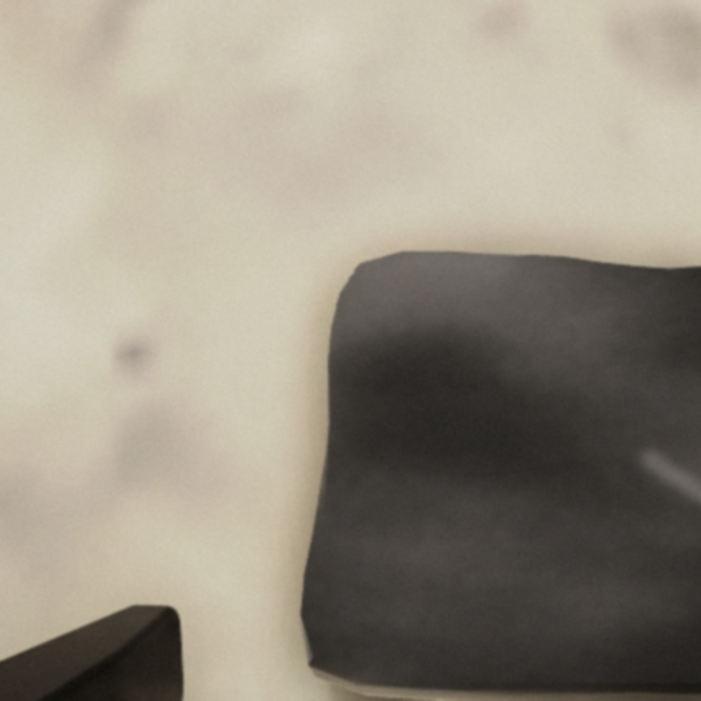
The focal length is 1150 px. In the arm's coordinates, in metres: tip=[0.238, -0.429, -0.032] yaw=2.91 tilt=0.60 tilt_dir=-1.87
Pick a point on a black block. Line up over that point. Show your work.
Black block: pixel (489, 432)
Going straight down, the gripper lands at: (599, 697)
Error right in the image: about -0.016 m
Error up in the image: about 0.032 m
Image right, in the arm's axes = (cos(yaw), sin(yaw)) = (cos(2.91), sin(2.91)) = (-0.973, 0.230)
Image up, in the arm's axes = (-sin(yaw), cos(yaw)) = (-0.230, -0.973)
Move = error right * image right + error up * image up = -0.016 * (-0.973, 0.230) + 0.032 * (-0.230, -0.973) = (0.008, -0.035) m
Target = tip + move = (0.238, -0.429) + (0.008, -0.035) = (0.246, -0.464) m
Length of the move = sqrt(0.008^2 + (-0.035)^2) = 0.036 m
Lined up before moving (within 0.02 m)? 0.036 >= 0.02, so no
